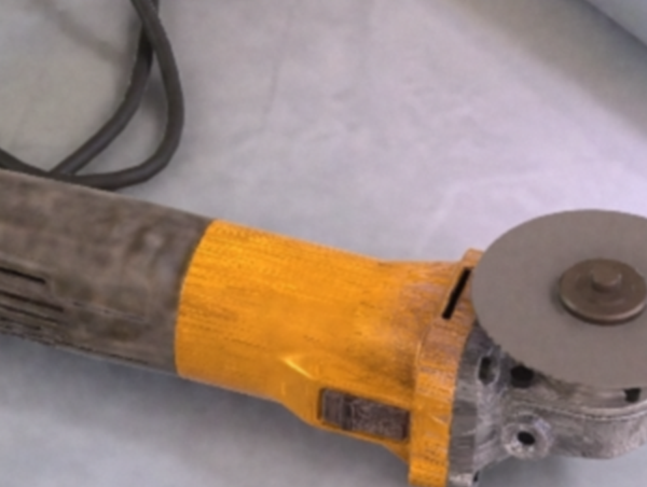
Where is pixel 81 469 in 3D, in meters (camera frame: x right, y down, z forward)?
(-0.083, 0.077, 1.274)

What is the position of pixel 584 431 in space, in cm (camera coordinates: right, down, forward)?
(8.7, 6.2, 124.4)

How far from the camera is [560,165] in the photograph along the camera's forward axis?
140.8 centimetres

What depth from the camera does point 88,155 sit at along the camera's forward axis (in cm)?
138.8

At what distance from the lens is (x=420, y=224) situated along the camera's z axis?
4.522 ft

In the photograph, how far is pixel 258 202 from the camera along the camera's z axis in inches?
54.43

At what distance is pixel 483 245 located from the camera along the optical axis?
1372 mm

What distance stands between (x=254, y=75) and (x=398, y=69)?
56 mm

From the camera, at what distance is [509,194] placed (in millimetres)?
1394

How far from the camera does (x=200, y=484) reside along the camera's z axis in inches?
50.07

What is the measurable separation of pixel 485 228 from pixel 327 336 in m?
0.140

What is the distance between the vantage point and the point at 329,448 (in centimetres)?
128.8

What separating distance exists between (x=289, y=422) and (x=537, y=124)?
192mm

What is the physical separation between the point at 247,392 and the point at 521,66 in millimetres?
228

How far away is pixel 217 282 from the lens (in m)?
1.266

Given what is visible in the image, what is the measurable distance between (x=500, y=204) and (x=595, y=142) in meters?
0.053

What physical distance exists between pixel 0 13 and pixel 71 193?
0.181 meters

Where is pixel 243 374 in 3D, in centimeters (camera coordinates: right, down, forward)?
(-2.7, 4.4, 127.5)
